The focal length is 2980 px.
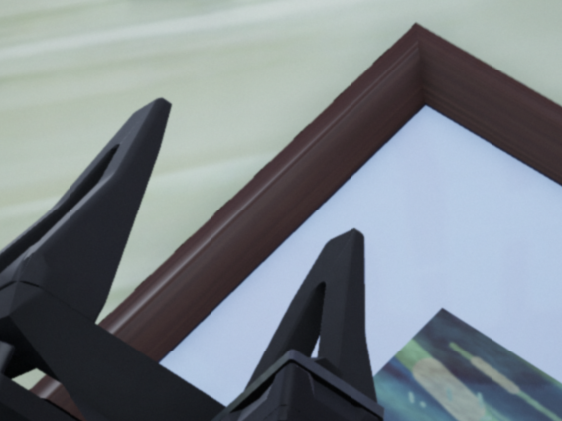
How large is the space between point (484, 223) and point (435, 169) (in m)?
0.03

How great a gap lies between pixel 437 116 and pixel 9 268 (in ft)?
0.91

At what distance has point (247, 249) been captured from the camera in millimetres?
890

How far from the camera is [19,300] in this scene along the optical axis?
2.144 ft

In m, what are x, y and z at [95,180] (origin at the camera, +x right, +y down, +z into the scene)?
(-0.044, -0.007, 0.716)

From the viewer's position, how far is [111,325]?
0.87 m

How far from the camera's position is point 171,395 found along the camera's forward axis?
26.26 inches

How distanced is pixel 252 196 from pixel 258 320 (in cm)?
4.0

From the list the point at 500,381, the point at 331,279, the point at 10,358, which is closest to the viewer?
the point at 10,358

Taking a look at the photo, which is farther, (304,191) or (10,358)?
(304,191)

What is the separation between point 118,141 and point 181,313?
0.555ft

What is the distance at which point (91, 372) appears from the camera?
66.0 centimetres

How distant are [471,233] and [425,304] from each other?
2.8 centimetres

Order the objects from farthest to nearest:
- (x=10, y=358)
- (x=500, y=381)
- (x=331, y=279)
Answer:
(x=500, y=381), (x=331, y=279), (x=10, y=358)

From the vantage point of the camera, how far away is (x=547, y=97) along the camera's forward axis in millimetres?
900

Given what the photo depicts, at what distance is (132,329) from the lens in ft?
2.86

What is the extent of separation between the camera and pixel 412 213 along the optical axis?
0.89m

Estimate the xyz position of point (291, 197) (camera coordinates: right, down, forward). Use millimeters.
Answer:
(3, -4, 897)

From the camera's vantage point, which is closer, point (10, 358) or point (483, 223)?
point (10, 358)

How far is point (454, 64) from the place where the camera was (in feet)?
3.00

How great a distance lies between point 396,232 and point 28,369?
230 mm

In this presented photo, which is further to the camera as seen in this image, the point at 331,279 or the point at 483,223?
the point at 483,223

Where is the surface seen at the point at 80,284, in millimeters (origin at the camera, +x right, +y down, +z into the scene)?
(-44, 16, 661)
